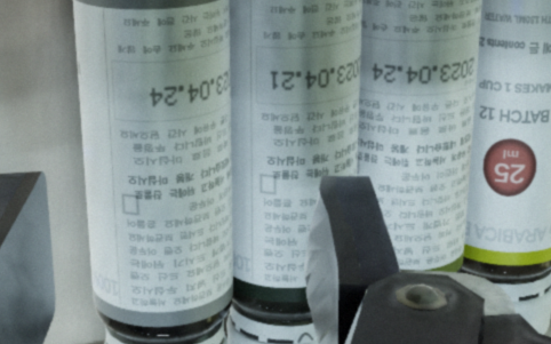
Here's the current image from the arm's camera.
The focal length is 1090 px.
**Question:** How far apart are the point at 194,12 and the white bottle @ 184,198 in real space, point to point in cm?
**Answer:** 2.9 cm.

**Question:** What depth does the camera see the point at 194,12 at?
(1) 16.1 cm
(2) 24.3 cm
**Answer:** (1) 16.1 cm

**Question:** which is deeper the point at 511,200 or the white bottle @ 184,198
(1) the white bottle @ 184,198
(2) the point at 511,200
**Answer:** (2) the point at 511,200

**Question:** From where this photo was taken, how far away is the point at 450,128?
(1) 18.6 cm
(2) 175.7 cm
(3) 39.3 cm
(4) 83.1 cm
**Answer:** (1) 18.6 cm

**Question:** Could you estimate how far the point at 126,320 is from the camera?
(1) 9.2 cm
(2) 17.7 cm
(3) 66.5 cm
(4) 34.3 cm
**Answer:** (2) 17.7 cm

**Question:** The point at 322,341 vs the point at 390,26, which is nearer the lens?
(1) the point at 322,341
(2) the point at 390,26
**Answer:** (1) the point at 322,341

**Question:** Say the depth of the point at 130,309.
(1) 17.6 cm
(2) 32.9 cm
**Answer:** (1) 17.6 cm

